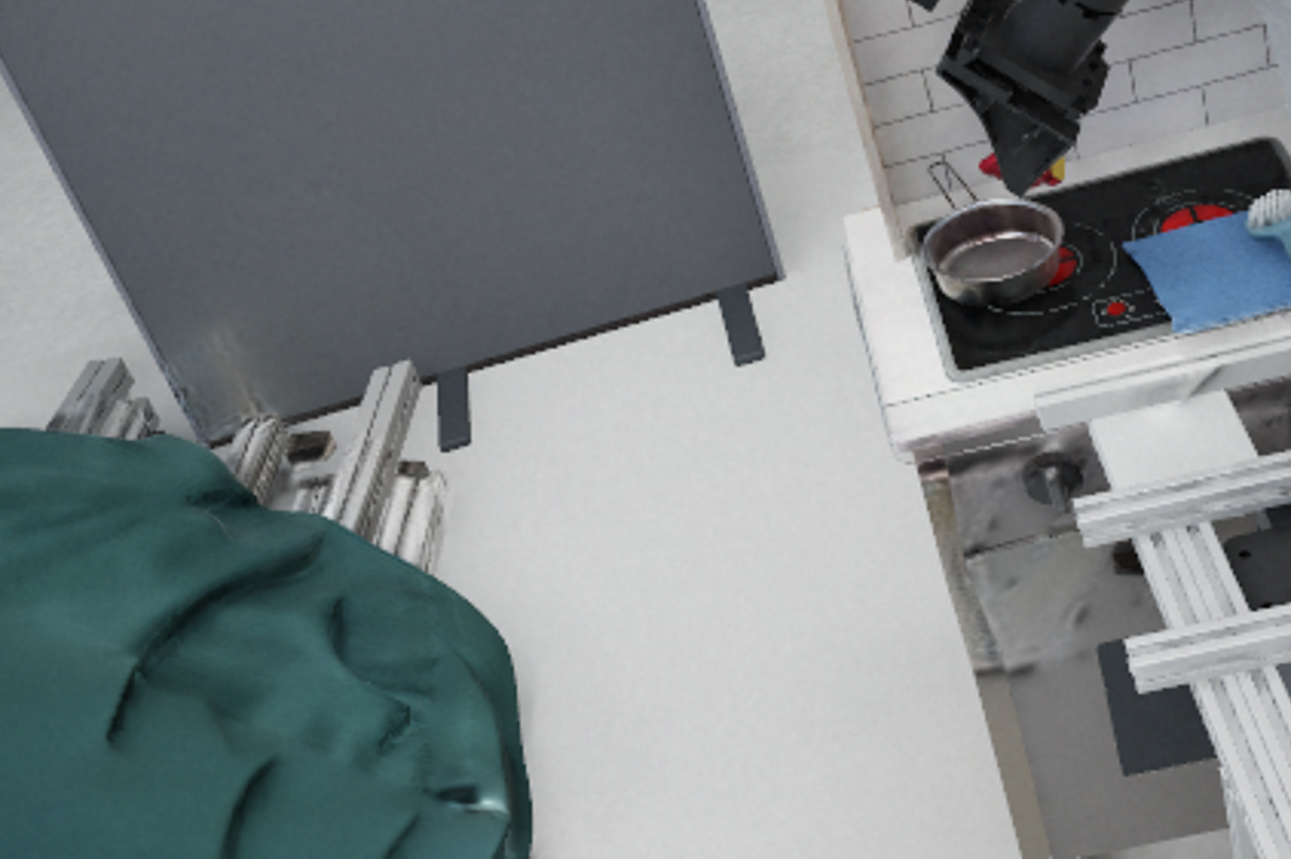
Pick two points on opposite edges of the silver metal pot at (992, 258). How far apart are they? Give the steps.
Physical size ≈ 9.8 cm
Edge pixels: (936, 225), (1055, 276)
Size in the image = √((1055 - 936)² + (276 - 225)²) = 129 px
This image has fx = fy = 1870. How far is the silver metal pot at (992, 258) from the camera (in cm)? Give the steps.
Distance from the camera = focal length × physical size / size in the image = 1870 × 9.8 / 129 = 142.1 cm
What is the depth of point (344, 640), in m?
1.934
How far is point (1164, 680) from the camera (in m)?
0.937
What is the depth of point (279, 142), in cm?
218.2
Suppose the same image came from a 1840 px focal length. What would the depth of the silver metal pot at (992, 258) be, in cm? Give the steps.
Distance from the camera = focal length × physical size / size in the image = 1840 × 9.8 / 129 = 139.8 cm
